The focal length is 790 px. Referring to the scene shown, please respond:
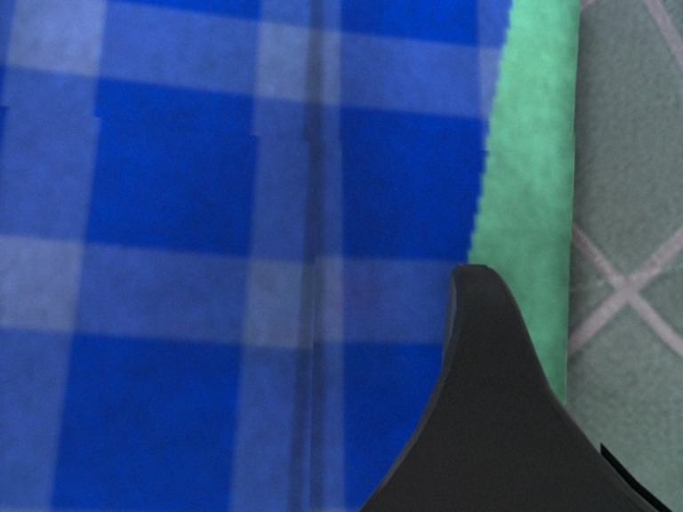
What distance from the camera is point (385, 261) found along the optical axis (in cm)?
13.2

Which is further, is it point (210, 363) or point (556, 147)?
point (556, 147)

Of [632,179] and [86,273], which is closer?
[86,273]

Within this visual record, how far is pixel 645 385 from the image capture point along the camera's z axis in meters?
0.142

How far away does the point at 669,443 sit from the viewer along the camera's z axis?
0.141m

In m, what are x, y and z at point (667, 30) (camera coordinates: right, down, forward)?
(0.066, -0.046, 0.161)

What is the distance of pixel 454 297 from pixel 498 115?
4.9cm

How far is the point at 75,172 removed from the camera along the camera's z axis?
0.125m

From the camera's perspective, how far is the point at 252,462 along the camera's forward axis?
12.1 cm

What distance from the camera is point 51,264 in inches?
4.77

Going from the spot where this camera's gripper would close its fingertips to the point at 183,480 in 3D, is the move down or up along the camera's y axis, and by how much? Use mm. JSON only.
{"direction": "down", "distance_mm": 24}

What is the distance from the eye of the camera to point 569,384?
139 millimetres

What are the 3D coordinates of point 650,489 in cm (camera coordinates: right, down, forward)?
(5.4, 4.1, 13.8)

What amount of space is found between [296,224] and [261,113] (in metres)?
0.020

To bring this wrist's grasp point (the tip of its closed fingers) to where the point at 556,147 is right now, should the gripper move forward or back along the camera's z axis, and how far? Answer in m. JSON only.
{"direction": "forward", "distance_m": 0.025}

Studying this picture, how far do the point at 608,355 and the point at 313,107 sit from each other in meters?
0.068

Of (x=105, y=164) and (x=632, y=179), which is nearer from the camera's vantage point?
(x=105, y=164)

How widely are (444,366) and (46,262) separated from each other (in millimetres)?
68

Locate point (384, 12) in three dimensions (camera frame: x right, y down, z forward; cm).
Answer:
(0.8, -4.4, 14.3)

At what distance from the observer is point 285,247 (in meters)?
0.129

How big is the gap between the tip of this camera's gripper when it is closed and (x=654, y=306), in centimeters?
3.4

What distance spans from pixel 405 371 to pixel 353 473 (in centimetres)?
1.8

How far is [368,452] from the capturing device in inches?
4.90

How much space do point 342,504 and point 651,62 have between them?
0.344 ft

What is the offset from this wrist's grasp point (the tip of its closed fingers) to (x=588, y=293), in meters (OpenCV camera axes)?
(0.006, -0.002, 0.025)
